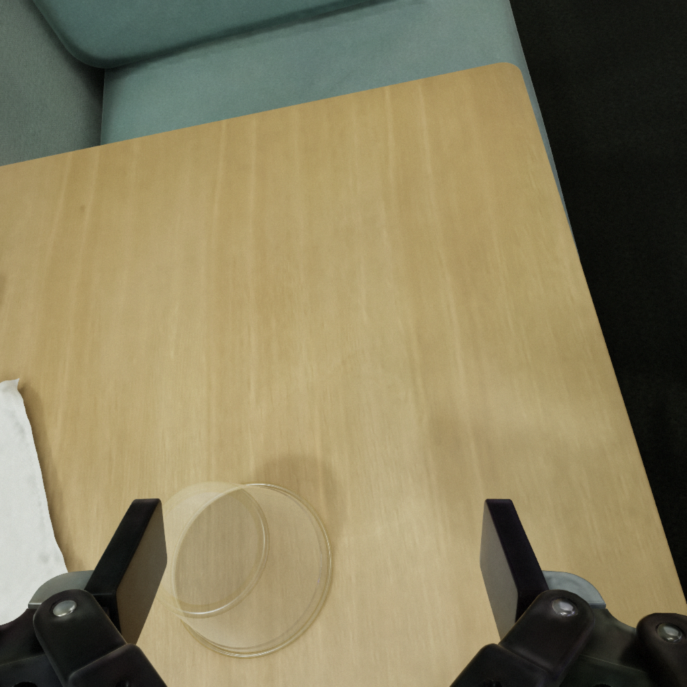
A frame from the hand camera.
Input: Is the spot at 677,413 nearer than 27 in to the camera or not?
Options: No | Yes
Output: No
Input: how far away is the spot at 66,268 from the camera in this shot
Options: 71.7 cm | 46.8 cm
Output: 46.8 cm
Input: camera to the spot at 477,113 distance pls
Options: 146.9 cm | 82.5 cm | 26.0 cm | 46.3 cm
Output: 46.3 cm
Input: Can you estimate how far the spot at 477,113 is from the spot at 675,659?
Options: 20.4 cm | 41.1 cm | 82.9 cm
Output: 41.1 cm
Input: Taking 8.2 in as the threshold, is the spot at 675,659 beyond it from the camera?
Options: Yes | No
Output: No
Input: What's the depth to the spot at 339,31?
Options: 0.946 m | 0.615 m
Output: 0.946 m
